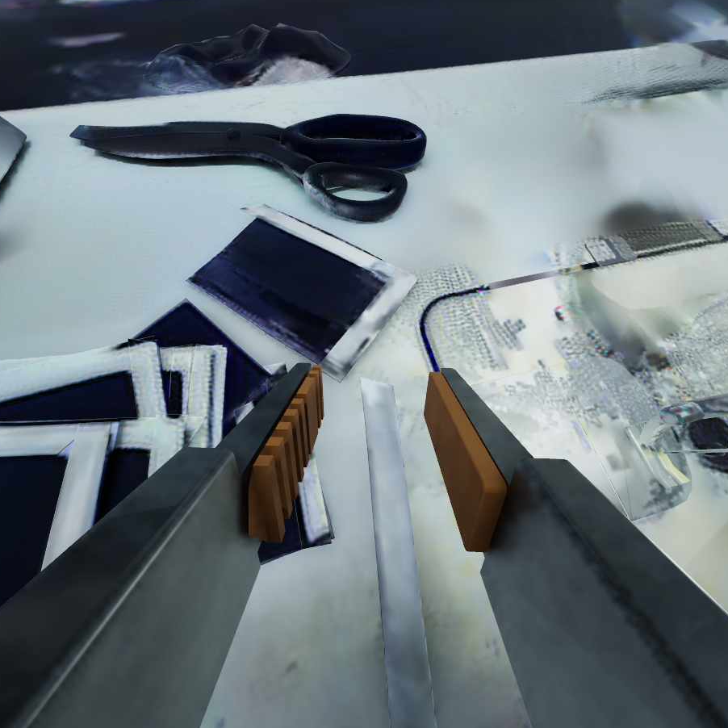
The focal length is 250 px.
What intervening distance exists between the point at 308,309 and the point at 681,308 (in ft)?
0.683

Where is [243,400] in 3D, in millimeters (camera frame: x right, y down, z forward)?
(-53, 17, 115)

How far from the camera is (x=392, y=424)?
112mm

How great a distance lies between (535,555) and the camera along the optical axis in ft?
0.084

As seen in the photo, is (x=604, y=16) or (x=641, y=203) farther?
(x=604, y=16)

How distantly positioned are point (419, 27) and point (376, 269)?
0.370 meters

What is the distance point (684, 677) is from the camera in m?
0.013

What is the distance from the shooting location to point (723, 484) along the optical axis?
100mm

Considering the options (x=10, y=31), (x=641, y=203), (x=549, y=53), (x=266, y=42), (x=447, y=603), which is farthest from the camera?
(x=10, y=31)

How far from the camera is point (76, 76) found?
0.854ft

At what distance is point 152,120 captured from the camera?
207 millimetres

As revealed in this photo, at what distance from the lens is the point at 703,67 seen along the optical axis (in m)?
0.231

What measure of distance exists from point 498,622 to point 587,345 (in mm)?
144

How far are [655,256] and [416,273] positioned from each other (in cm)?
15.0

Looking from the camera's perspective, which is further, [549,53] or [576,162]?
[549,53]

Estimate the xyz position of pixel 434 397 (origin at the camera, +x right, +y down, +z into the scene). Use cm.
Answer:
(1.8, 0.8, 6.0)

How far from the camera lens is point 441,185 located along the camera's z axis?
0.175 metres

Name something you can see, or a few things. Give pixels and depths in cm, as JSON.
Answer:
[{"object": "black scissors", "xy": [368, 160], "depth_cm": 16.8}, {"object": "silver-grey strip", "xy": [407, 721], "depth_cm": 7.7}]
